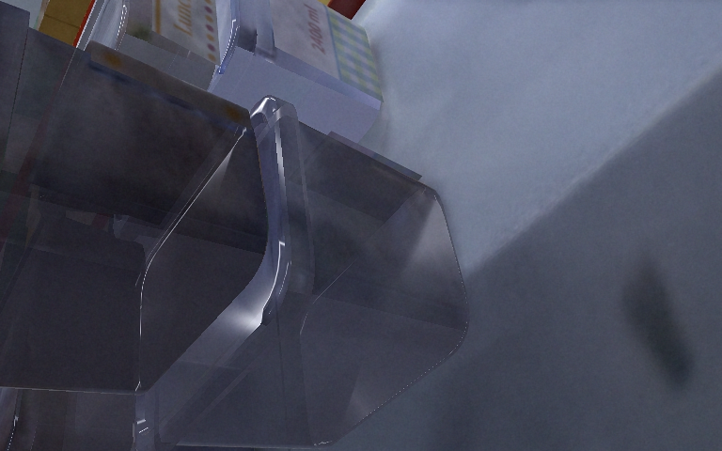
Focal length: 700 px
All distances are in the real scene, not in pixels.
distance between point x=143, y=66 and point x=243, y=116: 0.058 m
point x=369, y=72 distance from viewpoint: 0.556 m
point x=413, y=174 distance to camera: 0.478 m
